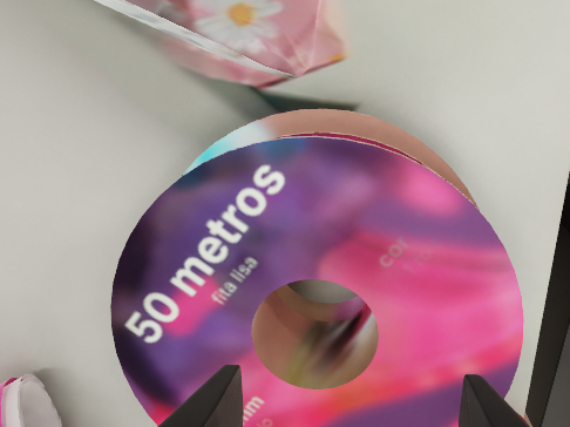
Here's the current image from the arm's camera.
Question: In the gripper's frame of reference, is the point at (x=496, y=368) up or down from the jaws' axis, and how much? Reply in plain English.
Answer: The up/down move of the end effector in its own frame that lines it up with the point at (x=496, y=368) is 27 millimeters down.

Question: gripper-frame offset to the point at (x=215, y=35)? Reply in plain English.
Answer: 45 millimeters left, 53 millimeters up and 90 millimeters forward, gripper frame.

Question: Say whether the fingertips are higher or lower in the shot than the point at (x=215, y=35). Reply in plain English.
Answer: The fingertips are lower in the shot.

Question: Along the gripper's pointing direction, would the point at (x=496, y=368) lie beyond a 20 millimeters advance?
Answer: yes

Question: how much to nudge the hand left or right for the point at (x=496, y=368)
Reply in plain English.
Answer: Looks like 38 millimeters right.

